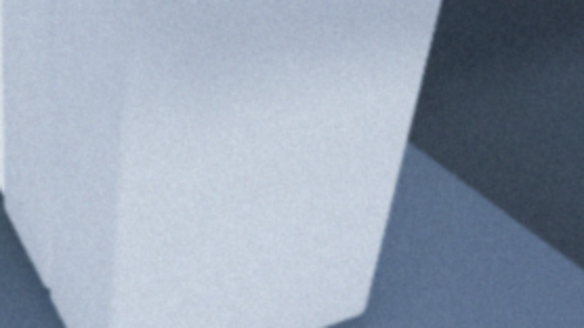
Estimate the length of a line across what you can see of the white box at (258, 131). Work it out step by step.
Actual size ≈ 14.1 cm
Edge pixels: (52, 128), (407, 134)
Size in the image = √((407 − 52)² + (134 − 128)²) = 355 px
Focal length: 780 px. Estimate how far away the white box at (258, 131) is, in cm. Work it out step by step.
Depth = focal length × actual size ÷ size in the image = 780 × 14.1 ÷ 355 = 31.0 cm
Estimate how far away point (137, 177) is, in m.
0.258
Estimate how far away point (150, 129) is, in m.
0.251
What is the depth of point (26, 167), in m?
0.355
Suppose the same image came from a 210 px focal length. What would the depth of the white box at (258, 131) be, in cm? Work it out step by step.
Depth = focal length × actual size ÷ size in the image = 210 × 14.1 ÷ 355 = 8.3 cm
